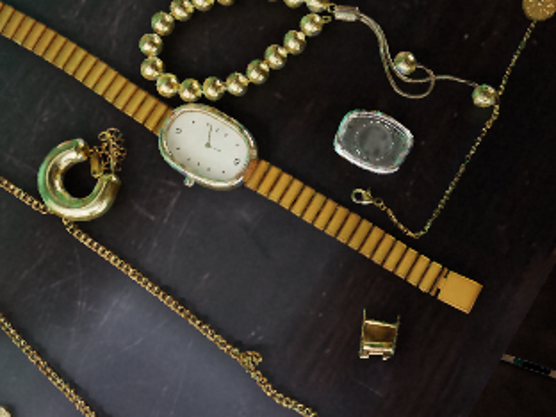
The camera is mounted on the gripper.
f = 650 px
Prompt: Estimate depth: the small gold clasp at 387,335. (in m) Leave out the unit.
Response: 0.188

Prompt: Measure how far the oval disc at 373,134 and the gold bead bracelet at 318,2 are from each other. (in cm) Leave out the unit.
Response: 4.3

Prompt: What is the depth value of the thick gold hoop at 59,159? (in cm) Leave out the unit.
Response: 21.3

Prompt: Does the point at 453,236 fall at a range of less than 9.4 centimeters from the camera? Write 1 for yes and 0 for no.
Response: 0

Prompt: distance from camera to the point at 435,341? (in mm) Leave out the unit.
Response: 187

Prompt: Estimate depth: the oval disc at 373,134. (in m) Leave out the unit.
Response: 0.199

